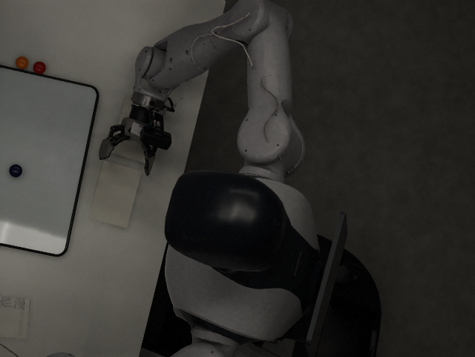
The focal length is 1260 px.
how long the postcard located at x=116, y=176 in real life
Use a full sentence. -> Tip to tip, the postcard located at x=116, y=176 measures about 0.14 m.
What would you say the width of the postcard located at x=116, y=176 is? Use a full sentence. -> The breadth of the postcard located at x=116, y=176 is about 0.09 m.
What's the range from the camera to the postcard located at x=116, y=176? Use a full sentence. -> The postcard located at x=116, y=176 is at a depth of 3.00 m.
